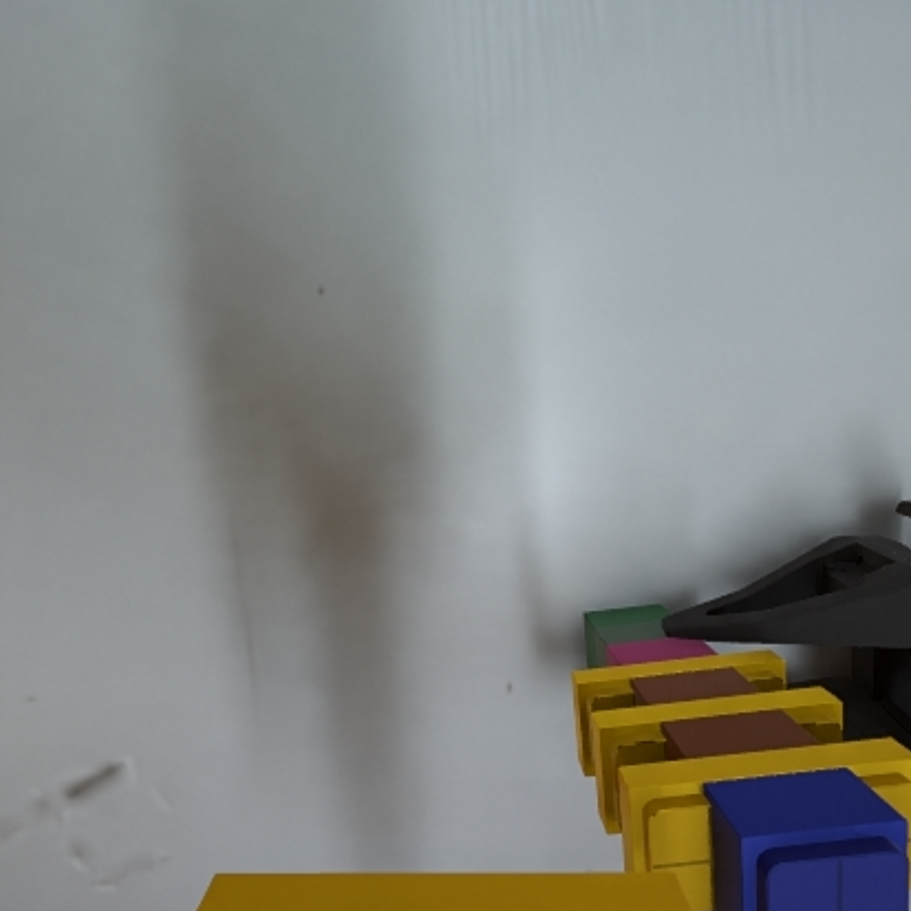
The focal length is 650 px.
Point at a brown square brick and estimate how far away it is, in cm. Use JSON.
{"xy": [691, 742], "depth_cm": 15.9}
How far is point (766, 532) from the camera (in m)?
0.259
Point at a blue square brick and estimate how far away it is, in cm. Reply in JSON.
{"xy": [781, 885], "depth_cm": 12.0}
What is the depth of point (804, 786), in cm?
13.7
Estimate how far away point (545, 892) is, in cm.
8.6
